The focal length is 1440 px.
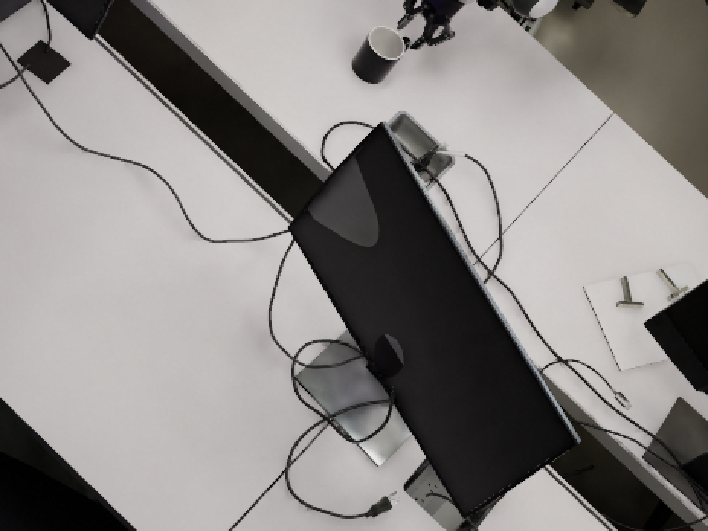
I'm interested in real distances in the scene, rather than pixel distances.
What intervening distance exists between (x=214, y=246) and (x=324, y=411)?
37.6cm

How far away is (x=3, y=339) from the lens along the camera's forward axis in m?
2.487

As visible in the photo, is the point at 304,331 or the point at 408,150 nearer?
the point at 304,331

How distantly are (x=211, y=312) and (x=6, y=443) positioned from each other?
30.58 inches

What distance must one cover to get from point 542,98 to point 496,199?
336 millimetres

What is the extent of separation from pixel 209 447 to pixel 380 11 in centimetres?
111.1

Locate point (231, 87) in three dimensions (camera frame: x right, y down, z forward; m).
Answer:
(-0.249, -0.361, 2.921)

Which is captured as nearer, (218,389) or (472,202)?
(218,389)

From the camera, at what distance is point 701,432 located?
2.960 meters

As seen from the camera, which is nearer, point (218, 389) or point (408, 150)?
point (218, 389)

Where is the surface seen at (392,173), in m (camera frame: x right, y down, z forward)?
(0.064, -0.151, 2.359)

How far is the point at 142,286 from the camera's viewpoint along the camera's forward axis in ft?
8.638

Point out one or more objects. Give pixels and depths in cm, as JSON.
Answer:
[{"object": "black square plate", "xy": [49, 72], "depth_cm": 275.6}, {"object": "mug", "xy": [376, 70], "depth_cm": 300.3}]

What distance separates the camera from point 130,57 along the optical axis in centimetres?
374.8

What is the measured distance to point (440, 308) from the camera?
236.2cm

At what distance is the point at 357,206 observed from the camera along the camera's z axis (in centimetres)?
244.7

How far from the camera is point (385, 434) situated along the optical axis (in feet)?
8.783

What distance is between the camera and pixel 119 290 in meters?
2.611
